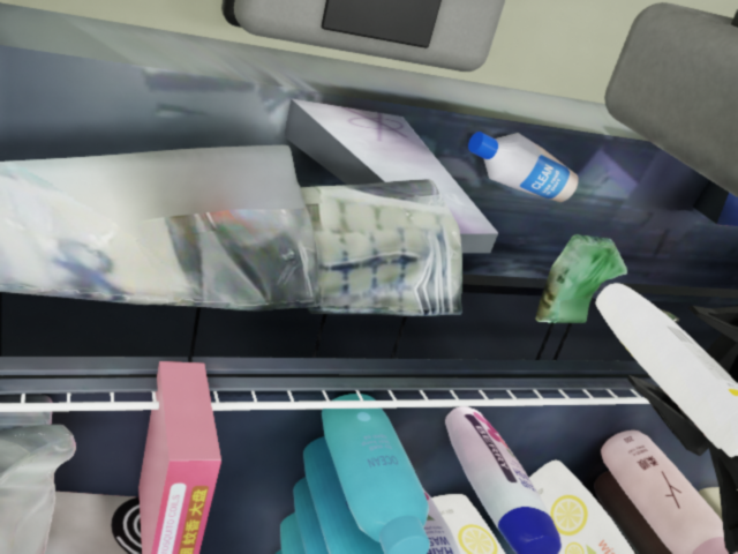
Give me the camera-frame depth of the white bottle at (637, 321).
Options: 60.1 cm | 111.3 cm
60.1 cm
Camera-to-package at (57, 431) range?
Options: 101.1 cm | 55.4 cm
55.4 cm
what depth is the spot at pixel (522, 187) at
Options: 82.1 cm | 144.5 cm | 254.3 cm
144.5 cm
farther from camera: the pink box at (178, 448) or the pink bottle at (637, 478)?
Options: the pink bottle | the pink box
the pink bottle
